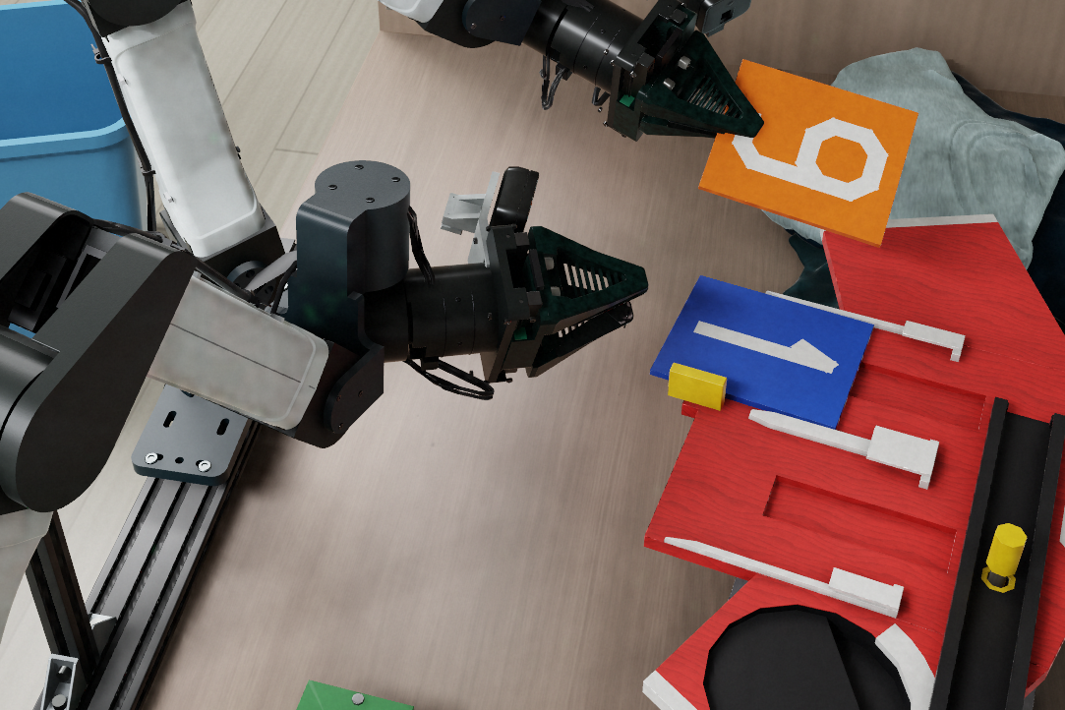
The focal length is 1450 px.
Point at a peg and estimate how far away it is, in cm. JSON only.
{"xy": [1006, 559], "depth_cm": 80.8}
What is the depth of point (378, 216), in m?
0.84
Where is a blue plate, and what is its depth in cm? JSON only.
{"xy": [804, 359], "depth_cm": 96.8}
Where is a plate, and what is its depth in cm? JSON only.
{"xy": [852, 177], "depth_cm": 97.5}
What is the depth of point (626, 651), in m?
0.93
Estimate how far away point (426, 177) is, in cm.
133.8
